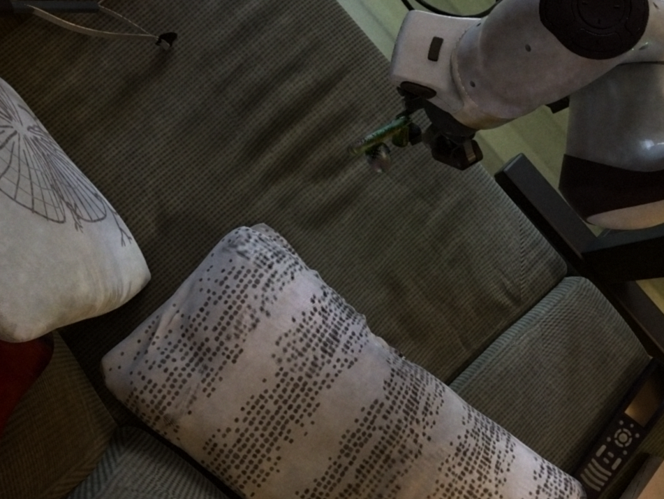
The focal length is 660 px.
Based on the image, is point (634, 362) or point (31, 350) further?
point (634, 362)

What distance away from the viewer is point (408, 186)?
3.224 ft

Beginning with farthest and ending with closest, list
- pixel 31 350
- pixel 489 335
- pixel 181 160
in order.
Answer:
pixel 489 335 > pixel 181 160 > pixel 31 350

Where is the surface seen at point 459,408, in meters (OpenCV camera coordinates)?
(0.158, 0.197, 0.821)

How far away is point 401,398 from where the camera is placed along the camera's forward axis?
77.8 centimetres

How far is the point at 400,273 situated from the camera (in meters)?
0.977

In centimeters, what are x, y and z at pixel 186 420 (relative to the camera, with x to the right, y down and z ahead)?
(-16.5, 19.4, 75.4)

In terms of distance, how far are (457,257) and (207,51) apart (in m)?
0.472

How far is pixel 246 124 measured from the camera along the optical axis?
95.2 cm

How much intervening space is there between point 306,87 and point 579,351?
1.833 feet

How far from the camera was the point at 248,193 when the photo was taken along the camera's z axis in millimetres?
947

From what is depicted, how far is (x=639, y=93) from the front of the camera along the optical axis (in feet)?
1.577

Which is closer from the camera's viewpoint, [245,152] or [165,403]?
[165,403]

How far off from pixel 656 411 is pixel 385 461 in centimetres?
46.3

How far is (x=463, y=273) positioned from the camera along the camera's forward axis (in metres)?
0.990

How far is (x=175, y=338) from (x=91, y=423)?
14.0 centimetres

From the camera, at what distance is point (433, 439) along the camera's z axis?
0.779 metres
